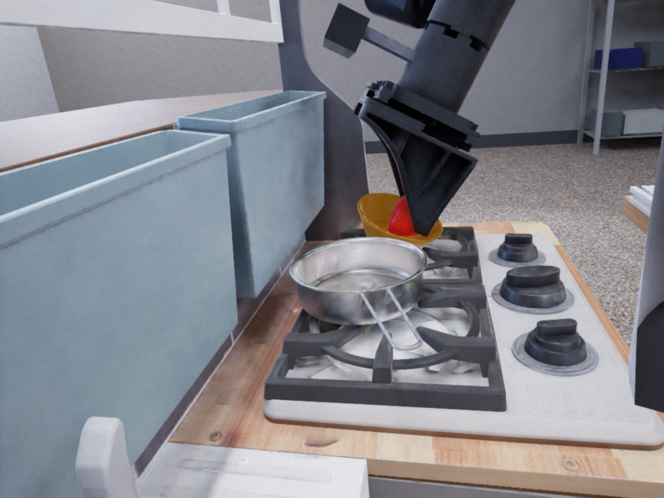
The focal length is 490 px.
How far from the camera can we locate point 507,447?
25.5cm

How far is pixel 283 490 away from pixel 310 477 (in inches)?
0.59

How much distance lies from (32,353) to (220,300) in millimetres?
136

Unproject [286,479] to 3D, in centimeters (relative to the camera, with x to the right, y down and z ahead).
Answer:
(-2.3, 11.6, 24.7)

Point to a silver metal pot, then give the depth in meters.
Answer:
(388, 270), 0.389 meters

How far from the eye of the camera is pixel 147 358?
0.21 meters

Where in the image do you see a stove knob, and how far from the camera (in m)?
(562, 347), 0.292 m

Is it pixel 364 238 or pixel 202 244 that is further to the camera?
pixel 364 238

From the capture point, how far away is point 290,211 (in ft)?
1.34

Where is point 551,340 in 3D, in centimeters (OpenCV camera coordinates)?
(13.2, 5.5, 29.6)

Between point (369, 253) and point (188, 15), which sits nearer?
point (188, 15)

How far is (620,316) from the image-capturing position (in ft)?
4.48

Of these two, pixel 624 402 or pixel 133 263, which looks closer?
pixel 133 263

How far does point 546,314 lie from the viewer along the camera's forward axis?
35.2 cm

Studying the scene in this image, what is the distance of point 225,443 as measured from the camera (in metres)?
0.28

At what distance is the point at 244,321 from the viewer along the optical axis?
39.3 cm

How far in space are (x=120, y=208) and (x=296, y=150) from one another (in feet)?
0.82

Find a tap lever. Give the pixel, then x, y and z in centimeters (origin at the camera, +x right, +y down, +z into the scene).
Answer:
[106, 449], at (-6.0, 5.3, 13.0)

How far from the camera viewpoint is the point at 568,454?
247 millimetres

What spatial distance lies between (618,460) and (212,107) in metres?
0.67
